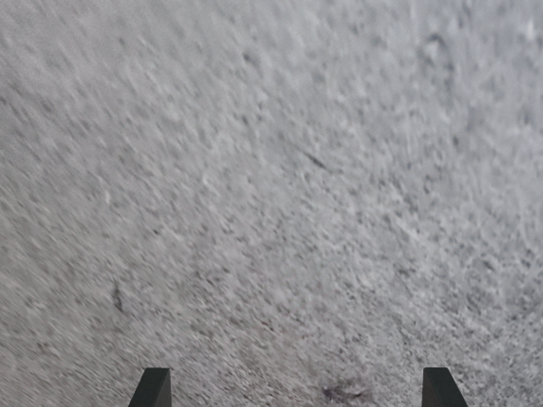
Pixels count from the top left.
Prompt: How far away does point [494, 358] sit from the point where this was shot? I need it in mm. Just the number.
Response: 442

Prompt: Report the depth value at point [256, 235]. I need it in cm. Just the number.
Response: 45.9

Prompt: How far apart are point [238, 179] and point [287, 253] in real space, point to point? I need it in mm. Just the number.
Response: 69

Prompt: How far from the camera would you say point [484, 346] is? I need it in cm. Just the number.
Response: 44.0

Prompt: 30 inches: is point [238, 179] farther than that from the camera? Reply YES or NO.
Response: NO

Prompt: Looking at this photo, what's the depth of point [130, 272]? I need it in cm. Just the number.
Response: 51.3

